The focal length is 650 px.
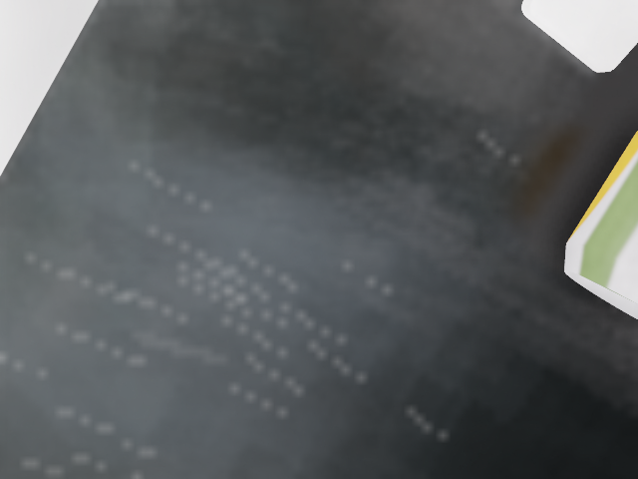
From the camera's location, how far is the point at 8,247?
0.158 metres

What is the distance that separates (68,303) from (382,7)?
0.362 ft

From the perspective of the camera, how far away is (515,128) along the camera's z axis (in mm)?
183

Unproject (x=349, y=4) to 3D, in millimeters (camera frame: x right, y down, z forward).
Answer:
(8, -60, 165)

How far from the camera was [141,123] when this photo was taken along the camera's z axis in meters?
0.159

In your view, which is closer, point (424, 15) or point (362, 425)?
point (424, 15)

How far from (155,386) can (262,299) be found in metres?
0.037

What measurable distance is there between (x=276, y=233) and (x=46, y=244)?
0.189 ft

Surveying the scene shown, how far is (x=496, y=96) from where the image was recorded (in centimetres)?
17.9

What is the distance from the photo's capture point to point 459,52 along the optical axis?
17.4 cm

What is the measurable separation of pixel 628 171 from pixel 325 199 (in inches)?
3.10

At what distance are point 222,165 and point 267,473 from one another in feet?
0.296

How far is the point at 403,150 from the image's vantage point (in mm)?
176

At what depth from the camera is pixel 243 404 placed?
181mm

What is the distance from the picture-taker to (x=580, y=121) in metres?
0.187

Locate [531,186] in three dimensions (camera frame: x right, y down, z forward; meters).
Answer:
(0.062, -0.015, 0.188)

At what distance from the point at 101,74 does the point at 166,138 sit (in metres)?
0.021

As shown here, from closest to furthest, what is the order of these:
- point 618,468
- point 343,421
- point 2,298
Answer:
1. point 2,298
2. point 343,421
3. point 618,468

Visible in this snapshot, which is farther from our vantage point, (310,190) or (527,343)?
(527,343)

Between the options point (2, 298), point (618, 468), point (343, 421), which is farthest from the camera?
point (618, 468)

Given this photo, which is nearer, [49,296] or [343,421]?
[49,296]

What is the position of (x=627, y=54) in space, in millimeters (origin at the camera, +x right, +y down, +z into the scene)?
(89, -53, 186)

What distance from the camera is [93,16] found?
152mm
